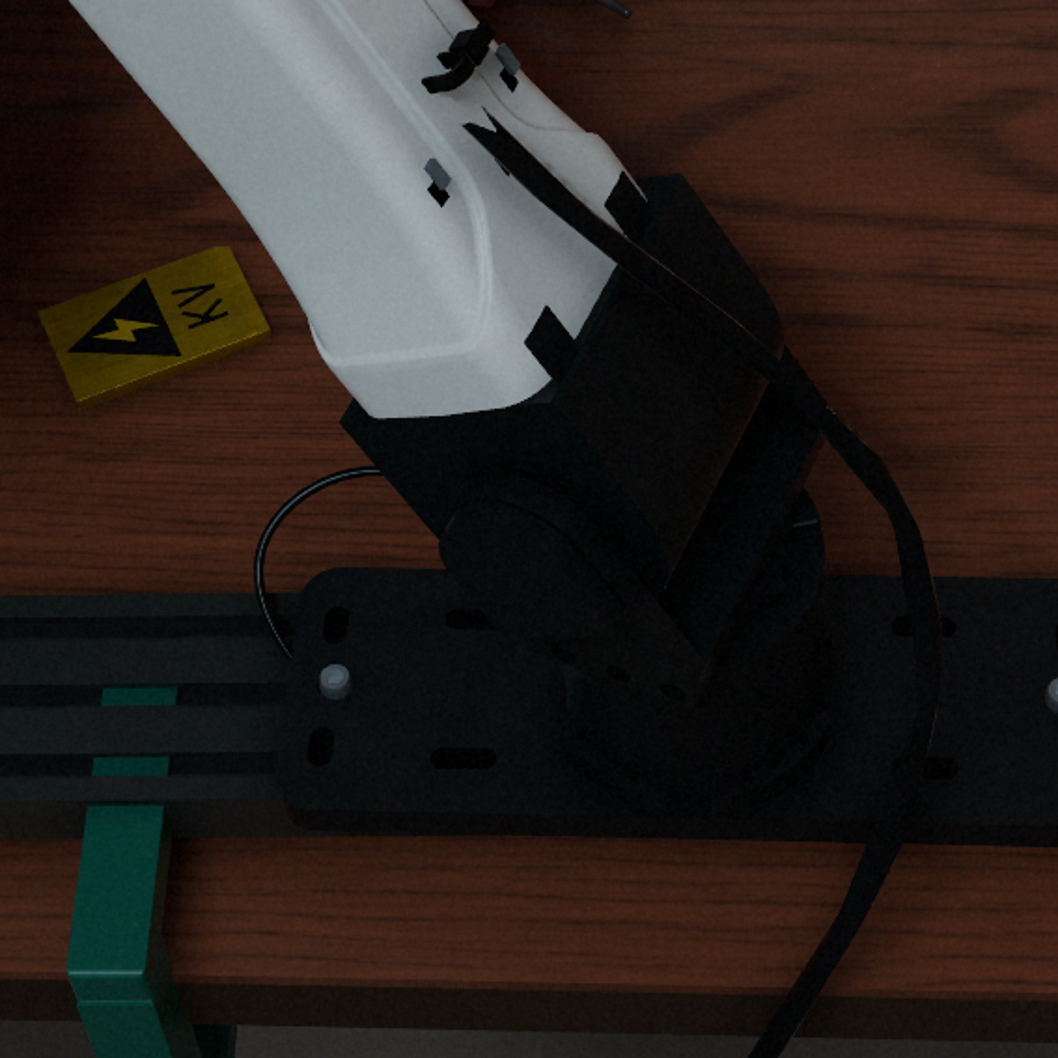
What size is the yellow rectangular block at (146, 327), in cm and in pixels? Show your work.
Actual size ≈ 5.8 cm
Edge pixels: (58, 361), (251, 289)
Size in the image = sqrt((251 - 58)^2 + (361 - 289)^2) = 206 px
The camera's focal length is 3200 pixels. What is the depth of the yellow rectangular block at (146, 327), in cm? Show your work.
Distance from the camera = focal length * actual size / size in the image = 3200 * 5.8 / 206 = 90.1 cm
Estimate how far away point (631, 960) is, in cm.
78.3
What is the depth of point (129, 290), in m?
0.913
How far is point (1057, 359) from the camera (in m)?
0.889
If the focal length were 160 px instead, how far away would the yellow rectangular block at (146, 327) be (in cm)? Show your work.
Distance from the camera = focal length * actual size / size in the image = 160 * 5.8 / 206 = 4.5 cm
